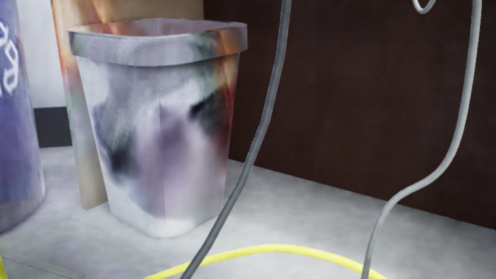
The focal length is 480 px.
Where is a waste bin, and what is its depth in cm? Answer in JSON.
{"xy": [179, 88], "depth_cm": 79.5}
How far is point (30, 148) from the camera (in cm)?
101.9
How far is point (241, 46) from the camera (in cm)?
85.6
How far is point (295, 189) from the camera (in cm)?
111.1
